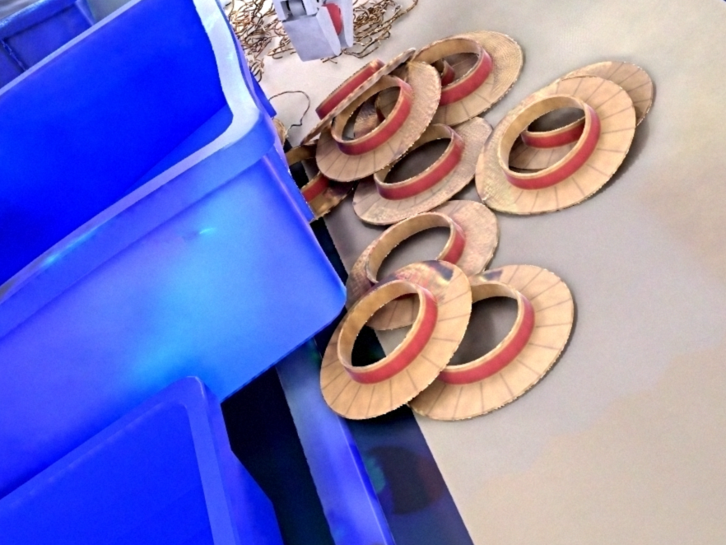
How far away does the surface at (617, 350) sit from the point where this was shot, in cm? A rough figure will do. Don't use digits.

Seventy-seven centimetres.

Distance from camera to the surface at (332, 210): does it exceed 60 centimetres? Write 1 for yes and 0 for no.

1

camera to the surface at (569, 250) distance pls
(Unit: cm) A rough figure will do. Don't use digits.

Eighty-seven centimetres.

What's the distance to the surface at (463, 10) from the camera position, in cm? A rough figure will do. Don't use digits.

One hundred twenty-two centimetres.

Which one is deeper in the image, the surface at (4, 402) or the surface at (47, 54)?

The surface at (47, 54).

